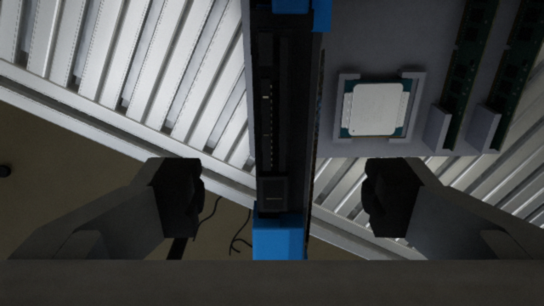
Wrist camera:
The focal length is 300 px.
1. what correction lines the end effector up with the ram stick near [527, 18]? horizontal and vertical
Reply in plain English.
About 170 millimetres right and 33 millimetres up.
2. what correction lines the end effector up with pixel [527, 194]? horizontal and vertical
Reply in plain English.
About 248 millimetres right and 127 millimetres down.
3. how much left or right till im lined up with the silver cpu
Reply in plain English.
My estimate is 85 millimetres right.
